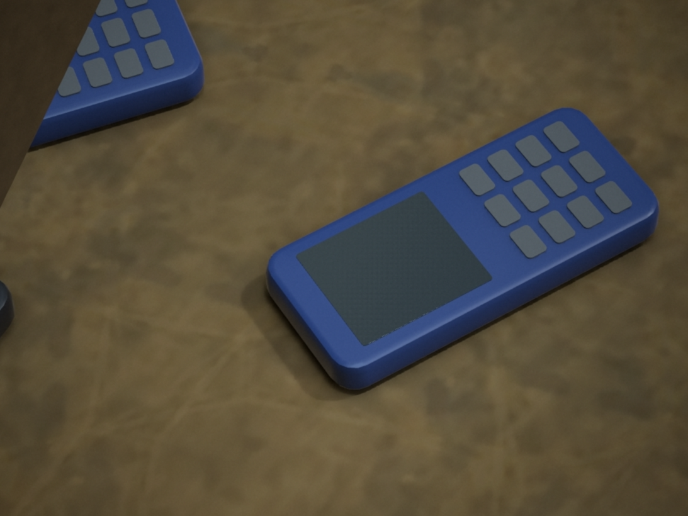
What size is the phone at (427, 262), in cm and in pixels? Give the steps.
Actual size ≈ 11.3 cm
Edge pixels: (297, 331), (624, 159)
Apparent size = √((624 - 297)² + (331 - 159)²) = 369 px
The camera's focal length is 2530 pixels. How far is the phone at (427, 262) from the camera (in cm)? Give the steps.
Distance from the camera = focal length × actual size / apparent size = 2530 × 11.3 / 369 = 77.5 cm
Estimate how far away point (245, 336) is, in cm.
73.6
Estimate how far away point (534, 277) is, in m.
0.728
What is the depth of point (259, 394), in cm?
72.4
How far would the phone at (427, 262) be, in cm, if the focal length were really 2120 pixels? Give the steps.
Distance from the camera = focal length × actual size / apparent size = 2120 × 11.3 / 369 = 64.9 cm
